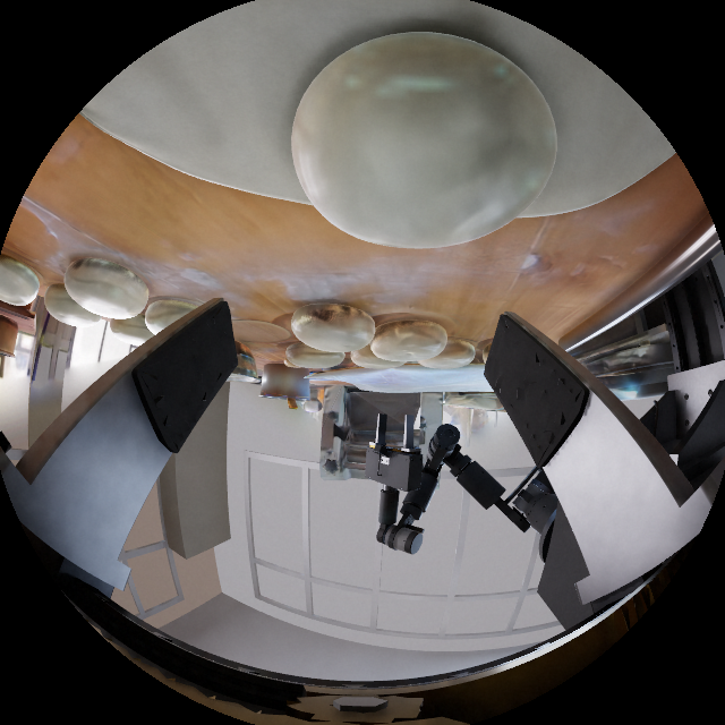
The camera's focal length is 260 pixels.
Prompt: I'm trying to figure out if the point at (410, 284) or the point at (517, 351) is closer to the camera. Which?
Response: The point at (517, 351).

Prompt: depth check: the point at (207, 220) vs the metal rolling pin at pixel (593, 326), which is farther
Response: The metal rolling pin at pixel (593, 326).

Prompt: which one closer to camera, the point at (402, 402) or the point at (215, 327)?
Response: The point at (215, 327).

